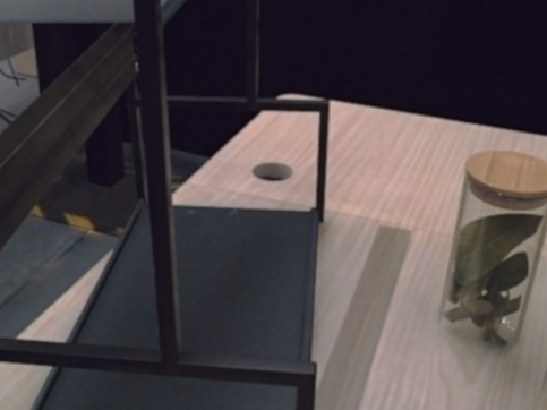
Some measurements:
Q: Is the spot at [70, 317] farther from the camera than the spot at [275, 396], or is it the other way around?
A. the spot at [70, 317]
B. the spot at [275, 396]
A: A
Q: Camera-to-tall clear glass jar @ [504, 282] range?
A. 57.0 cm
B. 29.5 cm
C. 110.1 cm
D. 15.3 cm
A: A
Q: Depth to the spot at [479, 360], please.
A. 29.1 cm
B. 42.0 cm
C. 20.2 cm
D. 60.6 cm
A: D
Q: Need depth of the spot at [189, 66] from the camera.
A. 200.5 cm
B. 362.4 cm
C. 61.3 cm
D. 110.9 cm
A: A
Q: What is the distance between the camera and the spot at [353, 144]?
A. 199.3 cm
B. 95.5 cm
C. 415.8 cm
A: B
